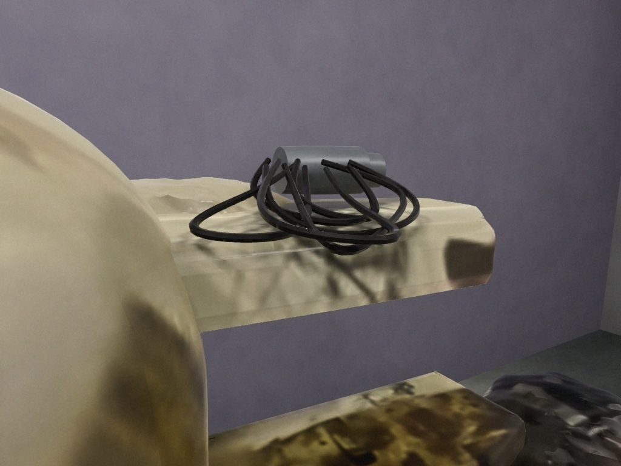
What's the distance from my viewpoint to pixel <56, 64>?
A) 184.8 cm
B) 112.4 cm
B)
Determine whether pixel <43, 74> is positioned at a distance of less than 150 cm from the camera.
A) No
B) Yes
B)
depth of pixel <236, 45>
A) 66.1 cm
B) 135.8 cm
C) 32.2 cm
B)
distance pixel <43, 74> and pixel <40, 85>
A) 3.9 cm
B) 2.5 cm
B)
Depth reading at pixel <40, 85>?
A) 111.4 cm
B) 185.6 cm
A)
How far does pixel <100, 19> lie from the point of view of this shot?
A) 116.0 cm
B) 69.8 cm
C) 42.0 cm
A)
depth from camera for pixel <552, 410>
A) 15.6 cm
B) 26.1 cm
B)
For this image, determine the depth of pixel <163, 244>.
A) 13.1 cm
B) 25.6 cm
A)
